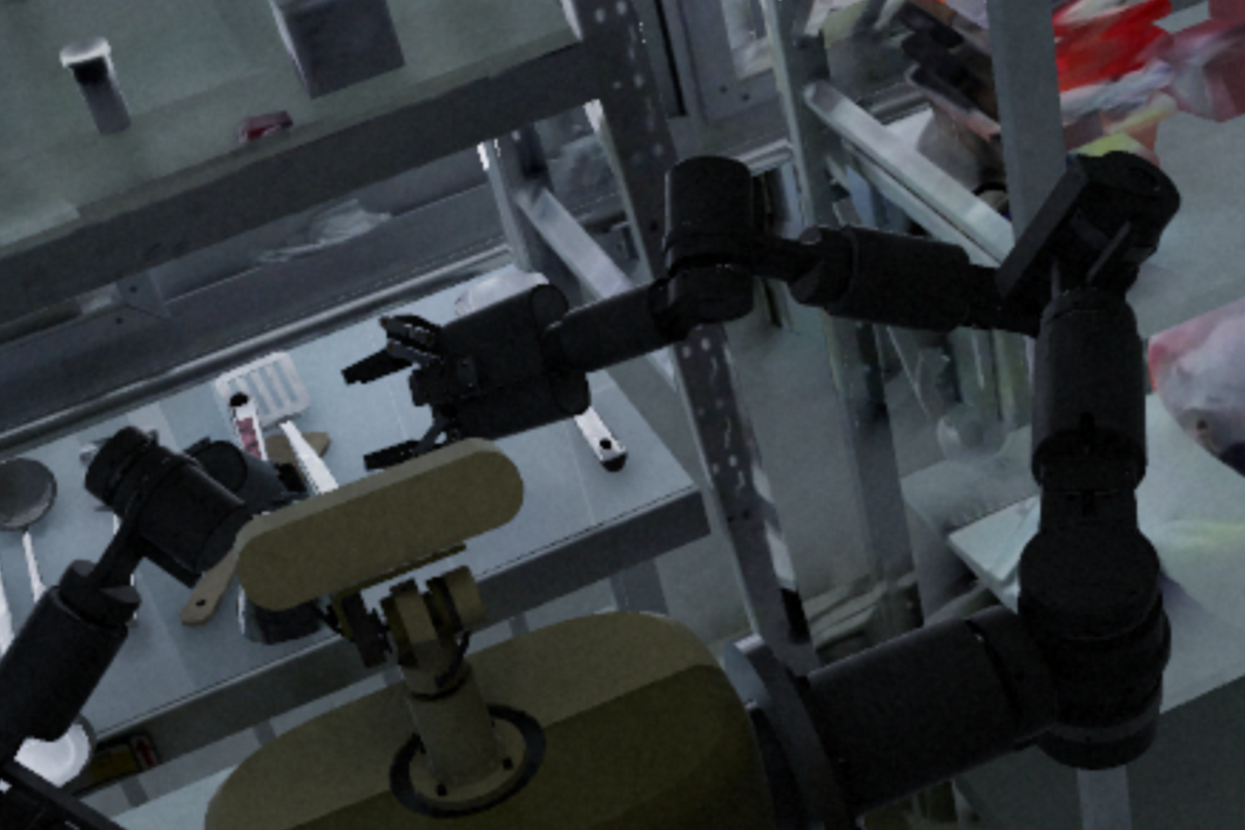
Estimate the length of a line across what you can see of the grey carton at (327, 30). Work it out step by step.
True size ≈ 8.2 cm
Edges: (284, 46), (389, 10)
Size in pixels = √((389 − 284)² + (46 − 10)²) = 111 px
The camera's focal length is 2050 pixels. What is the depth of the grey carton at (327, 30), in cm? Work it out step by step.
Depth = focal length × true size ÷ size in pixels = 2050 × 8.2 ÷ 111 = 151.4 cm
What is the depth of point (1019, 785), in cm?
271.6
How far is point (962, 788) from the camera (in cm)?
278.0
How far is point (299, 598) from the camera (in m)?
1.064
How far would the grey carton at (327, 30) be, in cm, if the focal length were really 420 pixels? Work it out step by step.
Depth = focal length × true size ÷ size in pixels = 420 × 8.2 ÷ 111 = 31.0 cm
